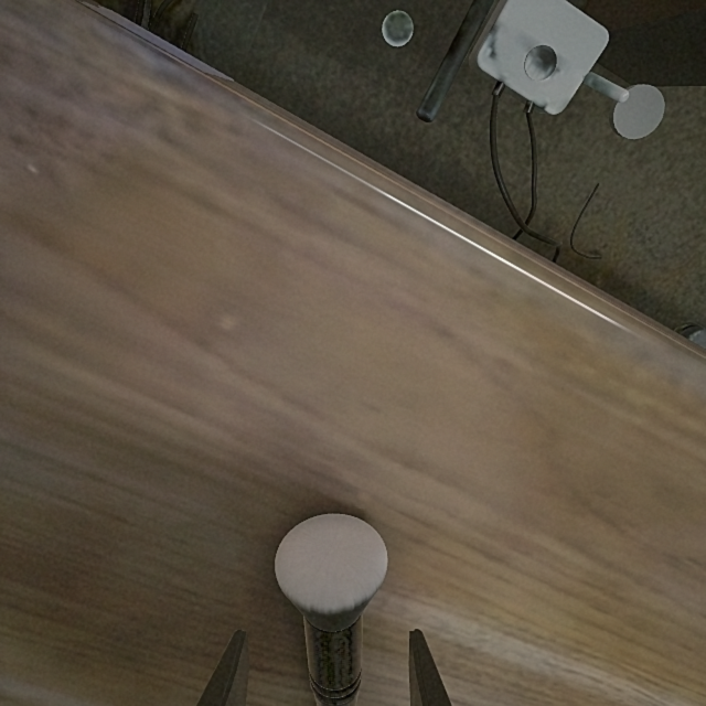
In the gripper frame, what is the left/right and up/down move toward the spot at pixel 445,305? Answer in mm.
Right: 29 millimeters / up: 84 millimeters.

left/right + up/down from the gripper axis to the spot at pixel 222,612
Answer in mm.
Left: 37 millimeters / down: 23 millimeters.

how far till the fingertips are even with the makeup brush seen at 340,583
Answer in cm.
0.7 centimeters.

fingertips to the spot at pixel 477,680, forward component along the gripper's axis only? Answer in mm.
47 millimeters.

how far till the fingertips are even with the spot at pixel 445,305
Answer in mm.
20 millimeters.

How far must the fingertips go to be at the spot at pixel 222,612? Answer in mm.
60 millimeters.

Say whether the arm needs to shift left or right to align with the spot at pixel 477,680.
Right.

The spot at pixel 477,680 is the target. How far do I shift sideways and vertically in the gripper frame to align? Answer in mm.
Right: 51 millimeters / down: 57 millimeters.

